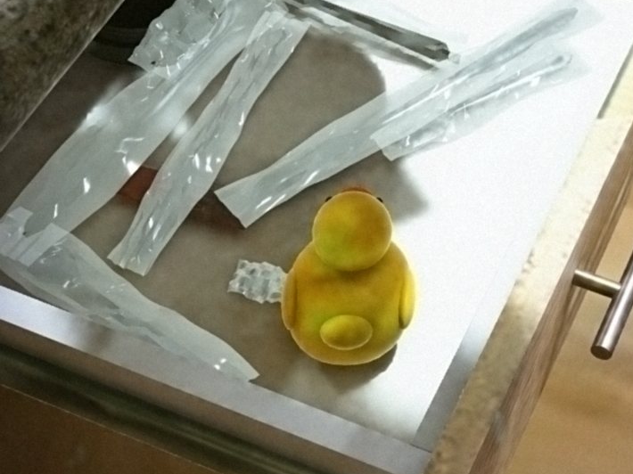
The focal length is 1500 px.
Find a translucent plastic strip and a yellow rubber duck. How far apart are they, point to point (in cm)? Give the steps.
Translucent plastic strip: at (168, 201), depth ≈ 79.2 cm
Yellow rubber duck: at (374, 285), depth ≈ 72.5 cm
Difference in the image plane ≈ 11.9 cm
Depth difference = 79.2 - 72.5 = 6.7 cm
Distance = √(difference in the image plane² + depth difference²) = √(11.9² + 6.7²) = 13.7 cm
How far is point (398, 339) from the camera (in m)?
0.74
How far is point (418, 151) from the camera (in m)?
0.83
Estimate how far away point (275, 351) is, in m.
0.75
